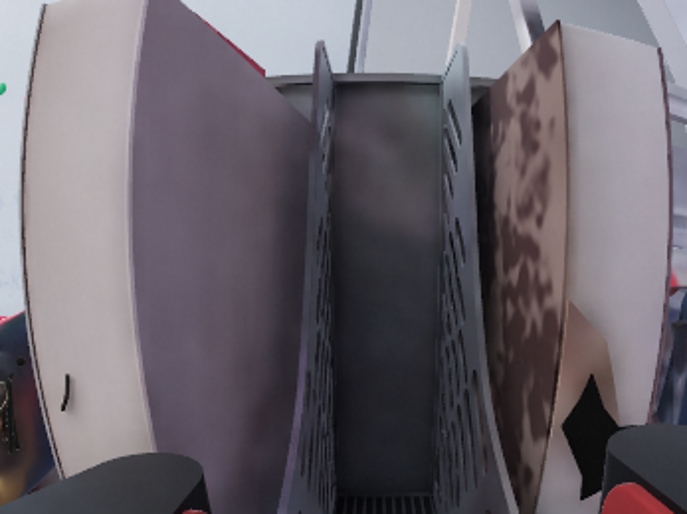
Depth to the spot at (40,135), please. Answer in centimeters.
about 10.1 cm

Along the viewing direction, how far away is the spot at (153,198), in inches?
about 4.2 in

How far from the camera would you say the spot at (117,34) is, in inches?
about 3.8 in

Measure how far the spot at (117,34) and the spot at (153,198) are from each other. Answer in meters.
about 0.047 m

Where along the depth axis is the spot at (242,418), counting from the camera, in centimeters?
about 16.0 cm

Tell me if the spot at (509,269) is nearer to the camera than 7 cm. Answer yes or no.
no

